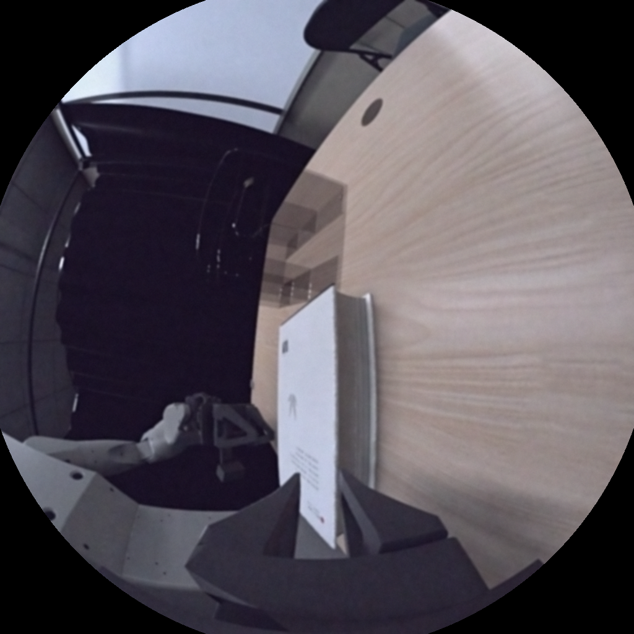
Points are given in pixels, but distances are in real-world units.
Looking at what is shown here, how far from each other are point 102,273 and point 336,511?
1910 millimetres

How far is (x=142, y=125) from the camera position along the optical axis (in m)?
0.757

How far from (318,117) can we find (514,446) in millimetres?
1805

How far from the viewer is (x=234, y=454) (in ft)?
5.215

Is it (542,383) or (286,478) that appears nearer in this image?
(542,383)

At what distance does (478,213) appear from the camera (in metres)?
0.100

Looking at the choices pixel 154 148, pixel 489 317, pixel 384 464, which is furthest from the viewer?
pixel 154 148

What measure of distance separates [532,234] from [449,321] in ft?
0.224

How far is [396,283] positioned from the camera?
16.4 centimetres

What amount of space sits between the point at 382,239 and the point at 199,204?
68.25 inches

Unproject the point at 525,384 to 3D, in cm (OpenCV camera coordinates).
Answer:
(9.4, 3.1, 7.1)

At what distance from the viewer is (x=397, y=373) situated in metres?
0.152

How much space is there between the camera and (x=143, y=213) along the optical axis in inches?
49.43

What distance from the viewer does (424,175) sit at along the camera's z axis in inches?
5.48

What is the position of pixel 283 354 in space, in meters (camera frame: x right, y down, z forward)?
(-0.039, 0.044, 0.265)

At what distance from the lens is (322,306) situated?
0.181 metres

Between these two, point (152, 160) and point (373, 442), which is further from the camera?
point (152, 160)
